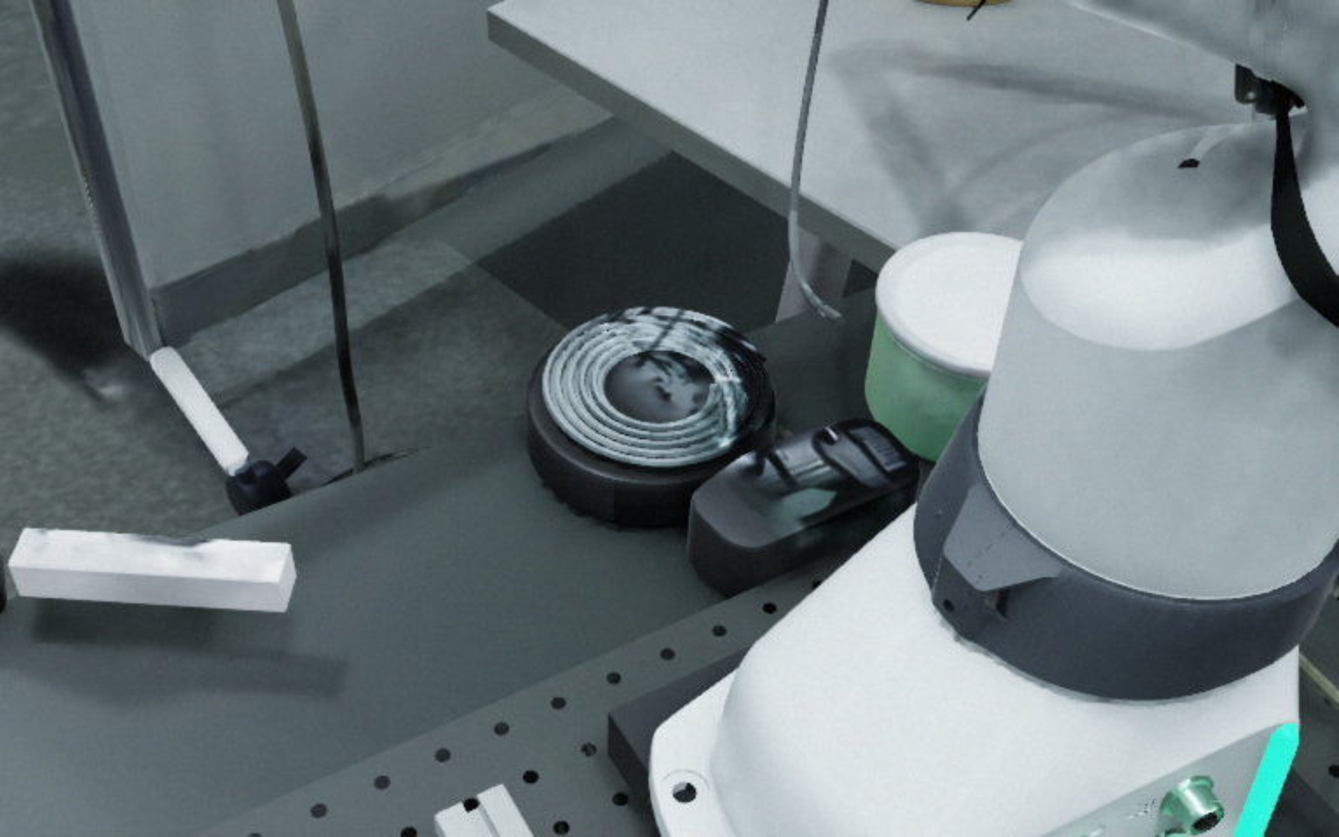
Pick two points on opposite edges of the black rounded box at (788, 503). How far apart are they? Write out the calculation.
Actual size: about 11.1 cm
Edges: (687, 548), (909, 450)
Apparent size = sqrt((909 - 687)^2 + (548 - 450)^2) = 243 px
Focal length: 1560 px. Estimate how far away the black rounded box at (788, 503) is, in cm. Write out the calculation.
Distance from the camera = focal length * actual size / apparent size = 1560 * 11.1 / 243 = 71.3 cm
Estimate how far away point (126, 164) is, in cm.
164.2
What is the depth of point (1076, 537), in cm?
43.6
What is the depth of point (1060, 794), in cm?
45.8
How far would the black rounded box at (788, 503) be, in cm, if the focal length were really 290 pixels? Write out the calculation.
Distance from the camera = focal length * actual size / apparent size = 290 * 11.1 / 243 = 13.2 cm
